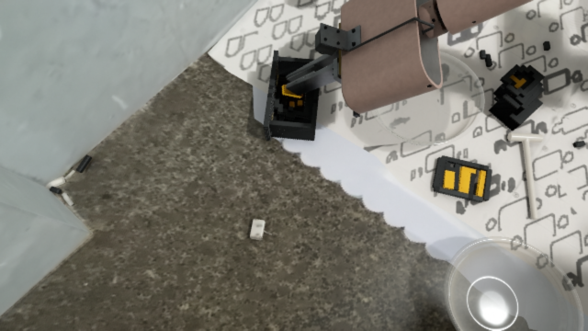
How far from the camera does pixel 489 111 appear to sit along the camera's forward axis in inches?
22.81

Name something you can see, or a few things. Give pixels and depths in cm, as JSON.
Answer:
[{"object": "white scalloped sheet", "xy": [378, 187], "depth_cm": 54.5}, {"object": "black rectangular box", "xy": [297, 115], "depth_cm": 56.5}, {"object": "small white block", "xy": [254, 230], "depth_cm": 51.8}]

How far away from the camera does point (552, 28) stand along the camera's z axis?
0.625 metres

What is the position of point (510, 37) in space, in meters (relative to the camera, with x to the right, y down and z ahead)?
(0.347, -0.206, 0.621)

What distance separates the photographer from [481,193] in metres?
0.531

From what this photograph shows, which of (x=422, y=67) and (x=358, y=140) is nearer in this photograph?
(x=422, y=67)

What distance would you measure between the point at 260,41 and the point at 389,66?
295mm

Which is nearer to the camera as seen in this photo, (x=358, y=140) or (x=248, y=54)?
(x=358, y=140)

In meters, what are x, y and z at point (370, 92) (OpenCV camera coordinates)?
(0.081, -0.077, 0.411)

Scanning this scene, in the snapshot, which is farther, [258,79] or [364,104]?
[258,79]

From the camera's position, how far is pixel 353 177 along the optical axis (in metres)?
0.550

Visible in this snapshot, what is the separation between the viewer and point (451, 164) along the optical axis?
55.4 cm

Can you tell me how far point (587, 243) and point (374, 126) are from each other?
0.321 m

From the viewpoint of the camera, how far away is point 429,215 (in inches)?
20.91

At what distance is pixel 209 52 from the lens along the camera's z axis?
611 millimetres

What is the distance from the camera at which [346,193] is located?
543 mm

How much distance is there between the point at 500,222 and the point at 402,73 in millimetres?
281

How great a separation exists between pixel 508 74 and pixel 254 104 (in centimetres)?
36.4
